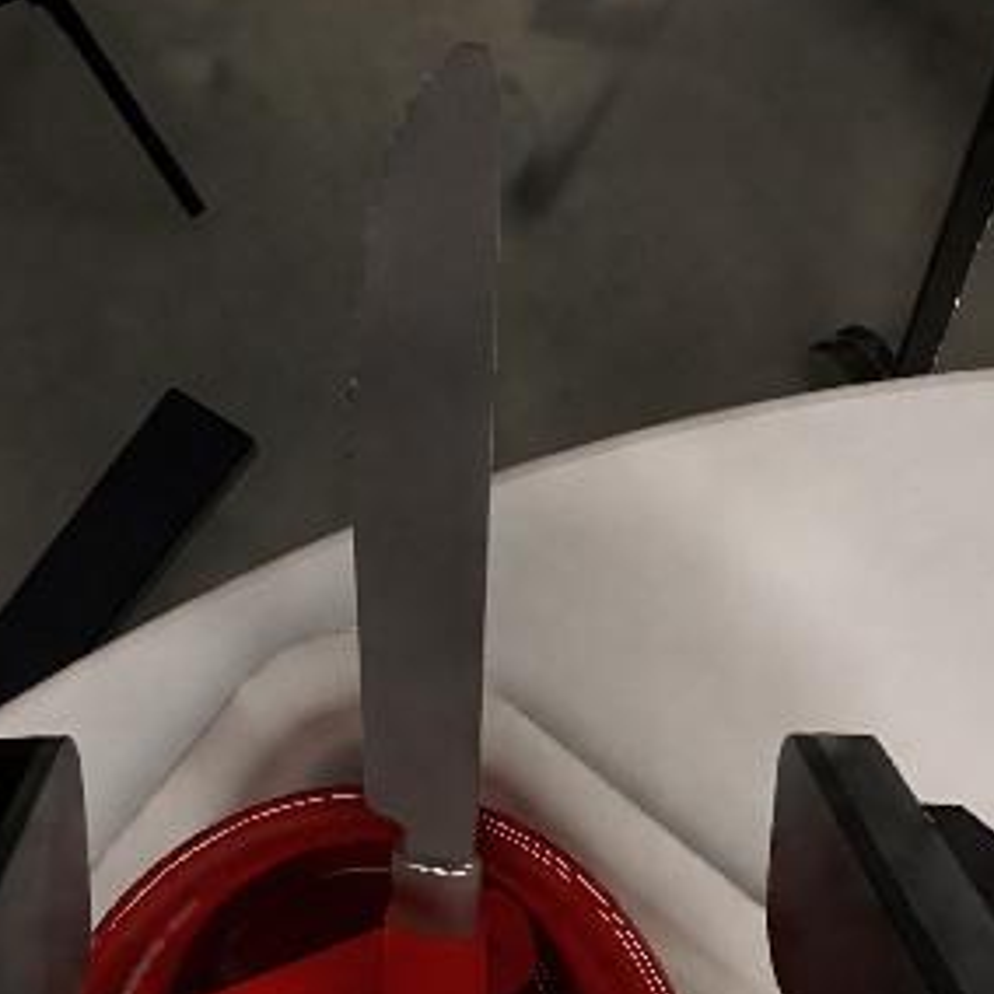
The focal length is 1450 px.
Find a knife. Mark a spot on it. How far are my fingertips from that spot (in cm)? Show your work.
Where the fingertips would meet: pixel (430, 818), depth ≈ 11.9 cm
Knife: pixel (414, 274), depth ≈ 15.0 cm
Ahead = object depth − fingertip depth = 15.0 − 11.9 = 3.1 cm
Right of the fingertips ≈ -0.1 cm
Down from the fingertips ≈ -4.7 cm
Distance = √(ahead² + right² + down²) = √(3.1² + (-0.1)² + (-4.7)²) = 5.6 cm
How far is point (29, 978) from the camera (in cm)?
9.5
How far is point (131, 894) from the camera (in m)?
0.195
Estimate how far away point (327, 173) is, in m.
1.094
